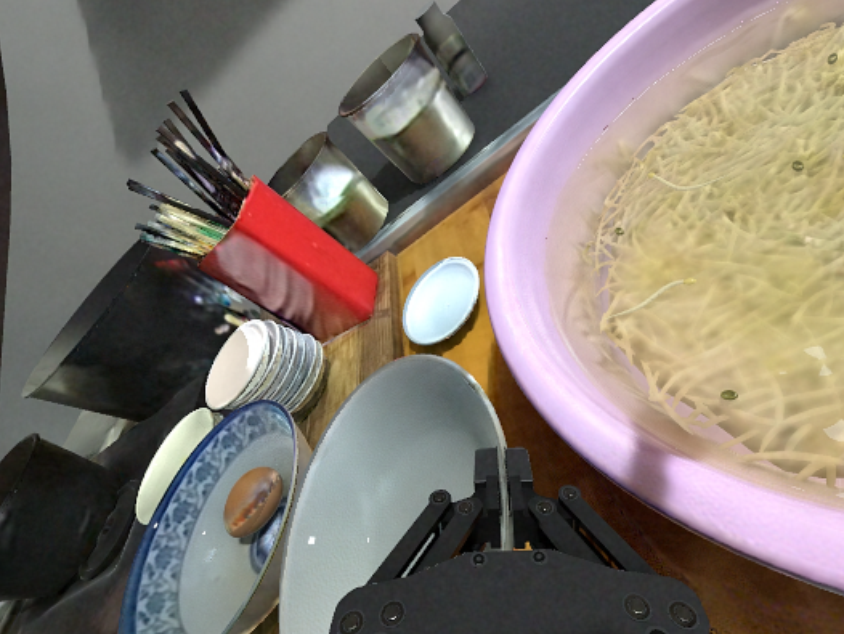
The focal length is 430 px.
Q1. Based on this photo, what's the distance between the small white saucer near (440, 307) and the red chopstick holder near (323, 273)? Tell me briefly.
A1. approx 128 mm

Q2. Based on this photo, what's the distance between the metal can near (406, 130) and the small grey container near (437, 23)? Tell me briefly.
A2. approx 183 mm

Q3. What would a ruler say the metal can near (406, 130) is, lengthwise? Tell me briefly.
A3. Maybe 171 mm.

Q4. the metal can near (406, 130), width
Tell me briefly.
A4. Around 112 mm, I'd say.

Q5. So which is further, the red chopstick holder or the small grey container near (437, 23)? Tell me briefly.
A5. The small grey container.

